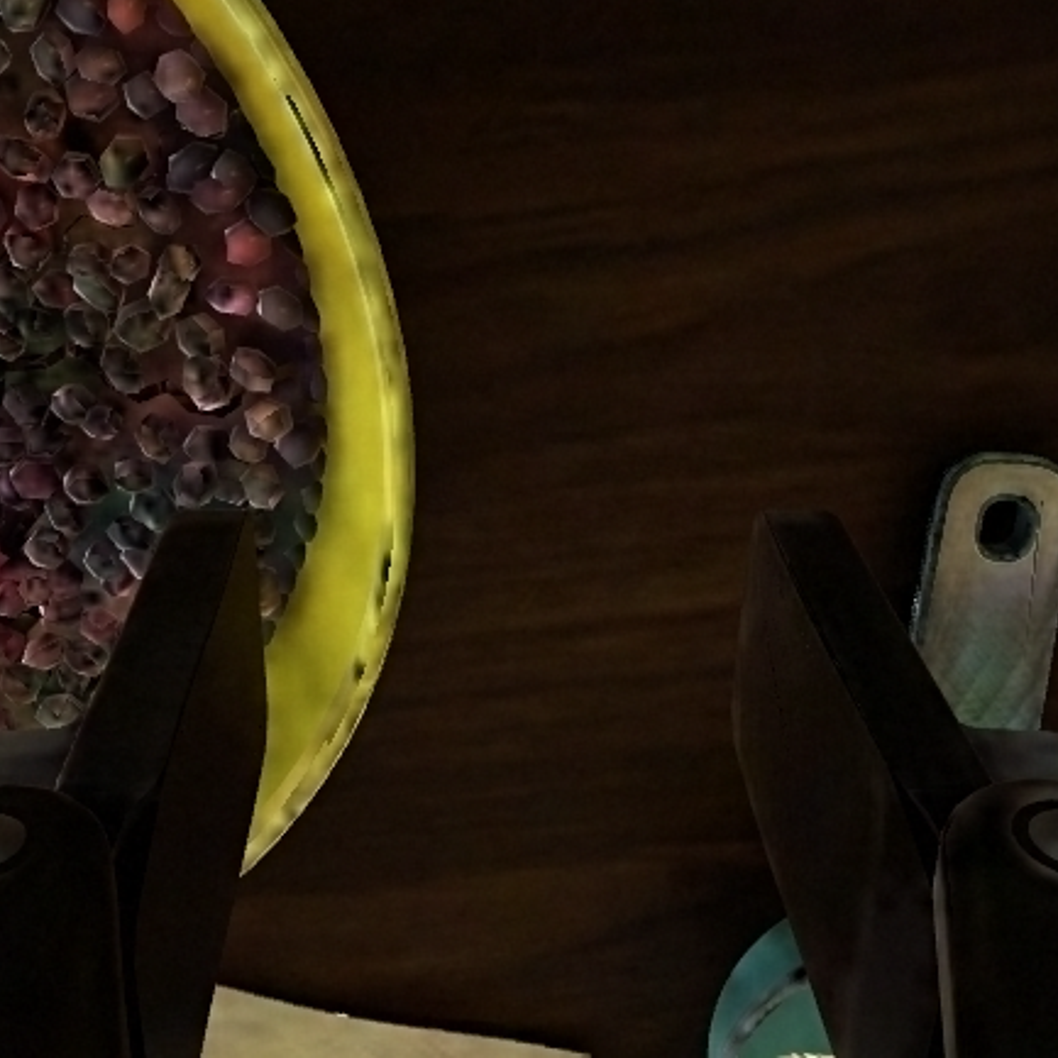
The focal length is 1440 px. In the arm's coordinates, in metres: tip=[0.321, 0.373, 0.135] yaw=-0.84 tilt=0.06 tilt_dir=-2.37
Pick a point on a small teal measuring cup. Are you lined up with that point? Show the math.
Small teal measuring cup: pixel (995, 634)
Spot straight below the gripper: (479, 213)
Gap right in the image ≈ 0.081 m
Gap up in the image ≈ -0.064 m
Image right, in the arm's axes = (cos(yaw), sin(yaw)) = (cos(-0.84), sin(-0.84)) = (0.667, -0.745)
Image up, in the arm's axes = (-sin(yaw), cos(yaw)) = (0.745, 0.667)
Move = gap right × image right + gap up × image up = 0.081 × (0.667, -0.745) + (-0.064) × (0.745, 0.667) = (0.006, -0.103) m
Goal = tip + move = (0.321, 0.373) + (0.006, -0.103) = (0.327, 0.270) m
Distance to move = √(0.006² + (-0.103)²) = 0.103 m
Lined up (within 0.02 m)? 0.103 ≥ 0.02, so no
